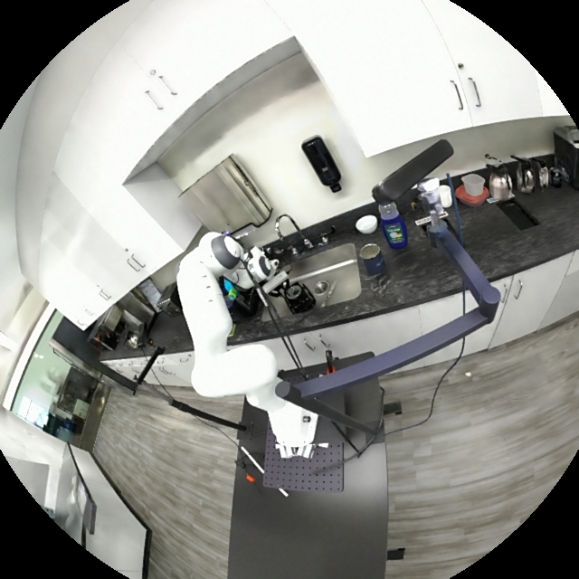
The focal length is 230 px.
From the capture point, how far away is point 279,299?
1380 mm

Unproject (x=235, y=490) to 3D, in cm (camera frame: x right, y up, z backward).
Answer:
(-21.7, -81.0, -64.6)

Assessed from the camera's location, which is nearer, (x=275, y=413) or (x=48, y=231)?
(x=275, y=413)

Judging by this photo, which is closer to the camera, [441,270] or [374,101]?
[374,101]

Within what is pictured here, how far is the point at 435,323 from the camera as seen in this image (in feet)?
2.835

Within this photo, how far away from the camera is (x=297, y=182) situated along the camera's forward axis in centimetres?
108.4

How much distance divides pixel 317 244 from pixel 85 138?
1382mm

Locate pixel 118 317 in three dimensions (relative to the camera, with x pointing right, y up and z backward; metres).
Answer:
(-1.555, -0.258, -1.648)

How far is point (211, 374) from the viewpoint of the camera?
19.51 inches

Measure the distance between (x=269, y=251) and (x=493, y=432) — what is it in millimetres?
1827

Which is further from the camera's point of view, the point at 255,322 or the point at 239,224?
the point at 255,322

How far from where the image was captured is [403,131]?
55.8 cm

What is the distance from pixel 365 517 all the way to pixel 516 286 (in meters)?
1.023

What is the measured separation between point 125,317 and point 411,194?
244.8cm

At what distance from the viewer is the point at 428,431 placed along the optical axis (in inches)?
40.40

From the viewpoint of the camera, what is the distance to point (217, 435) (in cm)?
179.1

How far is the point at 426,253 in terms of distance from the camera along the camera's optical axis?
0.843 metres
